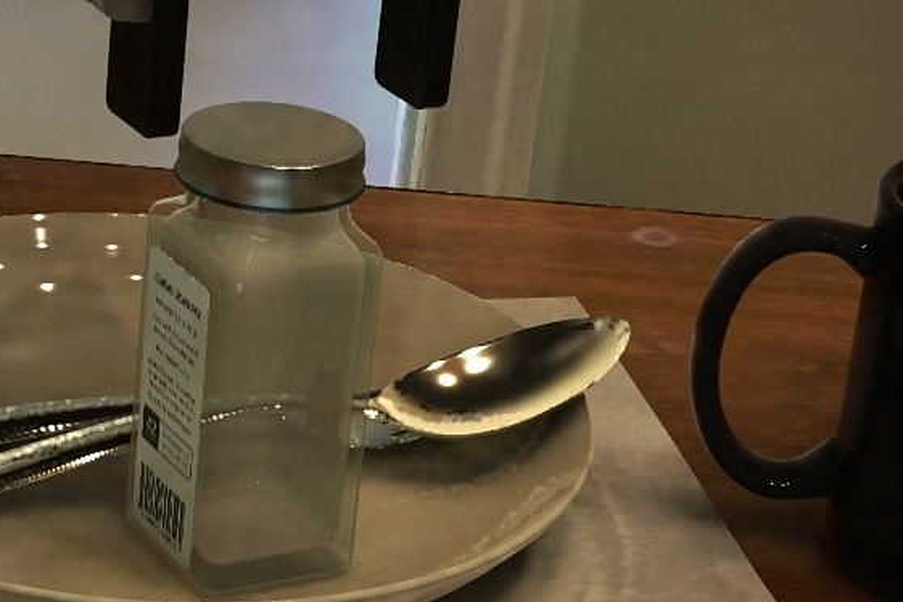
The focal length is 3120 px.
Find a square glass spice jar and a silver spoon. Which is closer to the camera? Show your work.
Square glass spice jar: at (264, 435), depth: about 70.8 cm
Silver spoon: at (527, 379), depth: about 80.2 cm
Depths: 70.8 < 80.2
Closer to the camera: square glass spice jar
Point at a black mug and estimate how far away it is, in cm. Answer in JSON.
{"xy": [849, 483], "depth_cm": 77.3}
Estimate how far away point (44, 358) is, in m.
0.831
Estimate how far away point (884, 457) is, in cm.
75.8
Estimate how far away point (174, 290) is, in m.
0.709
